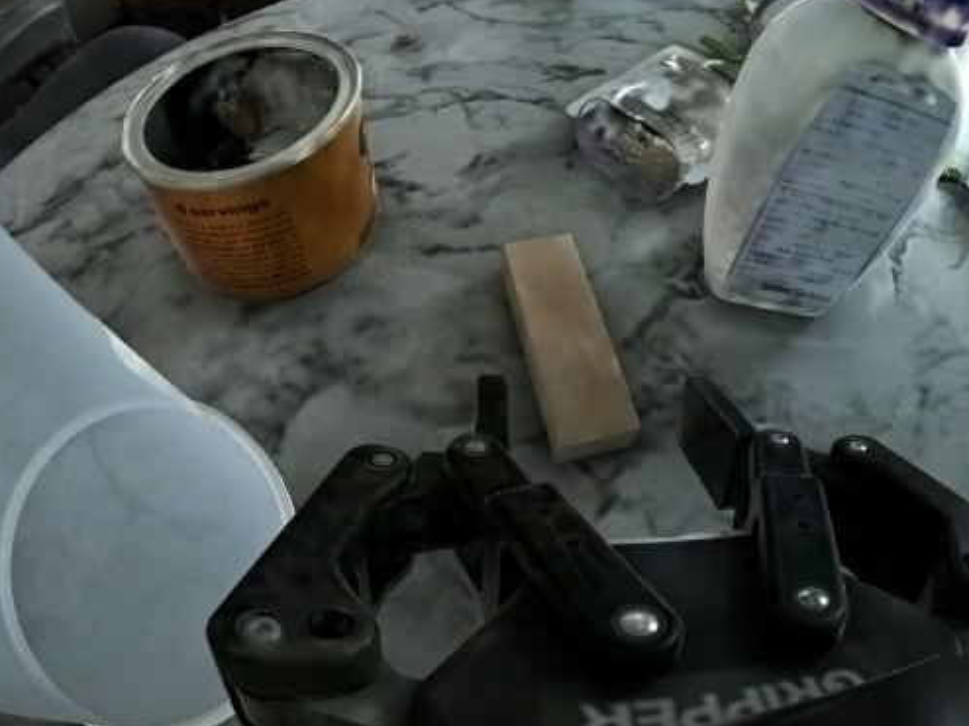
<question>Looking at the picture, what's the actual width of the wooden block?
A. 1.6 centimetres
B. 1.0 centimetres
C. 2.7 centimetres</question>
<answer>C</answer>
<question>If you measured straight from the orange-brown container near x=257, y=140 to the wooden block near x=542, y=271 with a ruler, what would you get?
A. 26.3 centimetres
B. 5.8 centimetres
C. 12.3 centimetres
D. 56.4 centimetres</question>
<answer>C</answer>
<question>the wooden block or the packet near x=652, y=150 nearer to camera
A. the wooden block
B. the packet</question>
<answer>A</answer>
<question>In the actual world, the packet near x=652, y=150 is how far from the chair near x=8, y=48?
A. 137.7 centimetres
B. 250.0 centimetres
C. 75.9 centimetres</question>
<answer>A</answer>
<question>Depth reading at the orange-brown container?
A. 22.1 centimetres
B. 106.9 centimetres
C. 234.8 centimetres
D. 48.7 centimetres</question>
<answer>A</answer>
